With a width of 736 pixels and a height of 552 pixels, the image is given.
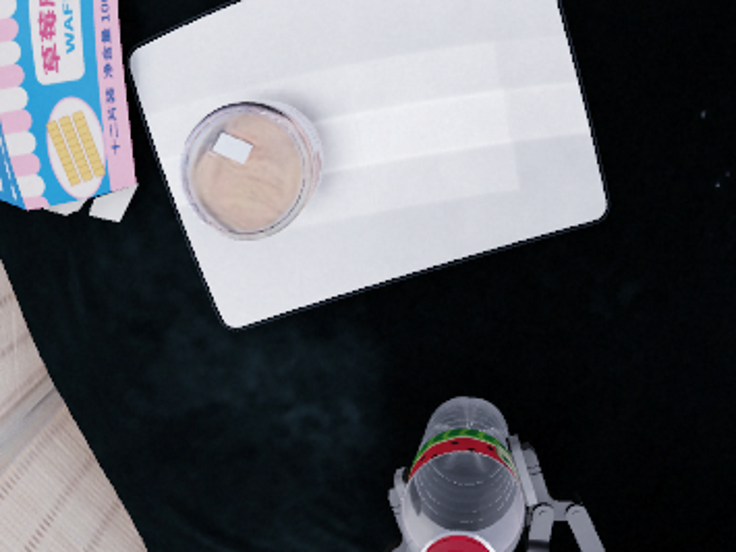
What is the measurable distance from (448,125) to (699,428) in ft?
1.141

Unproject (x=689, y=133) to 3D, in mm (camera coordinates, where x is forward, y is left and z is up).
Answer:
(383, -232, 110)

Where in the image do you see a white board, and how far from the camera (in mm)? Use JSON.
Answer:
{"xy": [419, 187], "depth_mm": 408}

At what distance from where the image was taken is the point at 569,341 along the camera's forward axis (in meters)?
0.442

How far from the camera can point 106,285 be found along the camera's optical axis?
1.484ft

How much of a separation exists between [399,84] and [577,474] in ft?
1.183

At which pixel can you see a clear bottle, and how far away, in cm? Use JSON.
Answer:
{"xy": [455, 467], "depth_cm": 25.7}

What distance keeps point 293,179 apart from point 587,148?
203 millimetres

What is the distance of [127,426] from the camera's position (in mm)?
491

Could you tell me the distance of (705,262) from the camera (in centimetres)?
41.3

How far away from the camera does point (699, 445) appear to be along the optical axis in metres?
0.466

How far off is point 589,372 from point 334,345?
0.675 feet

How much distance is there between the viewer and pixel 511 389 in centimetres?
45.8

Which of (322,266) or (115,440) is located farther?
(115,440)

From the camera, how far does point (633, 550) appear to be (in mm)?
510

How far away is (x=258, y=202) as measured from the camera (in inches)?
14.20

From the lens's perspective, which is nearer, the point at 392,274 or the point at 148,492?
the point at 392,274

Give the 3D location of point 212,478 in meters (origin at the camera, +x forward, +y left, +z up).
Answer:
(0.505, 0.146, -0.178)

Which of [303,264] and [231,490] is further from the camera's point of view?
[231,490]
